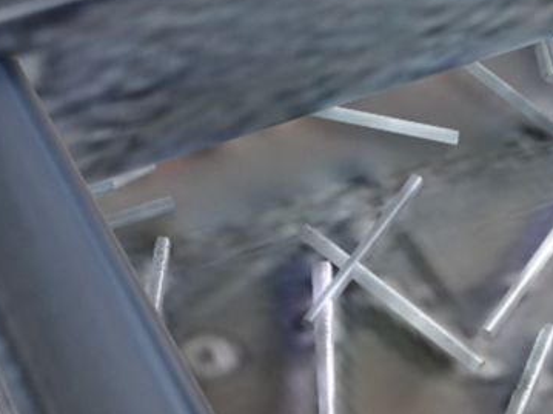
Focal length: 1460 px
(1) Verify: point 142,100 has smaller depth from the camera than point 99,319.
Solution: no
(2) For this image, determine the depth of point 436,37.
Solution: about 23.9cm
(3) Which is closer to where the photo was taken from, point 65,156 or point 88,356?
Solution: point 88,356
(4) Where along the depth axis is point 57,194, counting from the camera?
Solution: about 18.2cm
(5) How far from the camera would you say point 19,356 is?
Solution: about 16.4cm
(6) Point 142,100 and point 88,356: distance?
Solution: about 6.4cm
